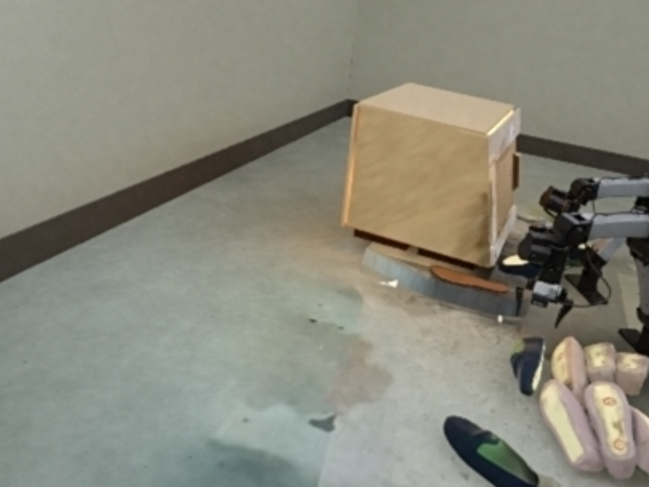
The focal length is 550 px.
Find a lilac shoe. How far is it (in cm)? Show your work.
Position in the image: (564, 428)
Edge pixels: (546, 383), (596, 470)
Apparent size = sqrt((596 - 546)^2 + (470 - 383)^2) = 100 px
Actual size ≈ 23.9 cm
Depth = focal length * actual size / apparent size = 550 * 23.9 / 100 = 131.4 cm
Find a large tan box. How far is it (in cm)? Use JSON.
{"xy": [460, 186], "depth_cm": 167.3}
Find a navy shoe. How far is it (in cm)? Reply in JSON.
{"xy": [520, 481], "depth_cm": 105.7}
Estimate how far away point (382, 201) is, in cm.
179.4
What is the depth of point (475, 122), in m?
1.665
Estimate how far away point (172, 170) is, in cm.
211.1
